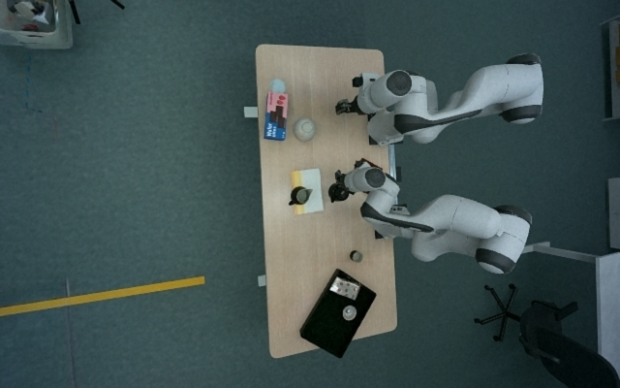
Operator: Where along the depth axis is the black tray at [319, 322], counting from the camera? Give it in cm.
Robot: Looks like 137 centimetres.
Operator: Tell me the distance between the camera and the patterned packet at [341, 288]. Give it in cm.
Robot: Its depth is about 136 centimetres.
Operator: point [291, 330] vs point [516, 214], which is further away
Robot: Looks like point [291, 330].
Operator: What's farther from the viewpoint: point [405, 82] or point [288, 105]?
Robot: Point [288, 105], by depth.
